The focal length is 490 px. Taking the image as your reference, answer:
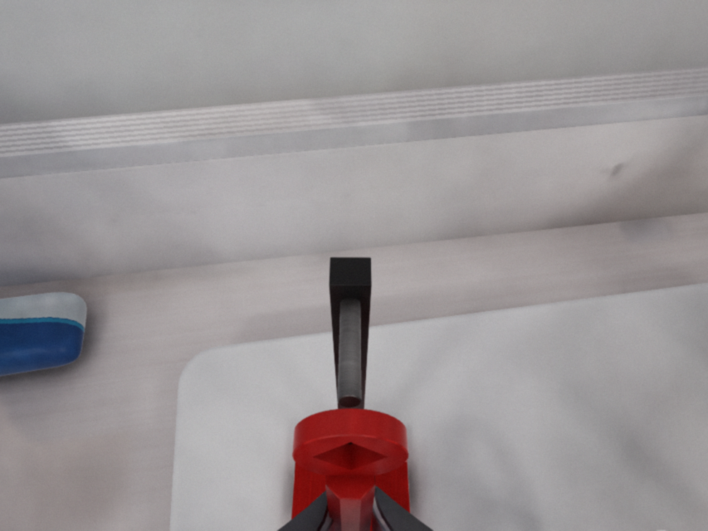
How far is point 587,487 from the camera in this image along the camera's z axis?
0.960 feet

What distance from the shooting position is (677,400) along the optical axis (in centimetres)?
32.3

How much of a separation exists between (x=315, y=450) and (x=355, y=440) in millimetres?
10

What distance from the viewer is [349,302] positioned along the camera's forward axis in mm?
142

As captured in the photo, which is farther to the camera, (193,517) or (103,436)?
(103,436)

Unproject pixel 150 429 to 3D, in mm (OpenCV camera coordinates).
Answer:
(-153, 123, 368)

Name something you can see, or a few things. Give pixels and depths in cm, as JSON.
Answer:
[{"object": "post", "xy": [348, 287], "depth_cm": 13.9}]

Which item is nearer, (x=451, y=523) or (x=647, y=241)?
(x=451, y=523)

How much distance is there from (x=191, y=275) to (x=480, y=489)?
0.30 meters

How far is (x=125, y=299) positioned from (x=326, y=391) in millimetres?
219

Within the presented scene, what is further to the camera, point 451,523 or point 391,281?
point 391,281

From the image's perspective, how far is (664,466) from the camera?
30.0 centimetres

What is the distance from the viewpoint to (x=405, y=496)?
0.910ft

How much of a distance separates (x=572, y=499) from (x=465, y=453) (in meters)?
0.07

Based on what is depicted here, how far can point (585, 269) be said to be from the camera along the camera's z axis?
0.45m

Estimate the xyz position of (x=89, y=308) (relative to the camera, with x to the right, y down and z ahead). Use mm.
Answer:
(-232, 37, 428)

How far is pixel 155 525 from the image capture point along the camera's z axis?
331 millimetres

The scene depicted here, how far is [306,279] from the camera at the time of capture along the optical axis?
0.45 meters
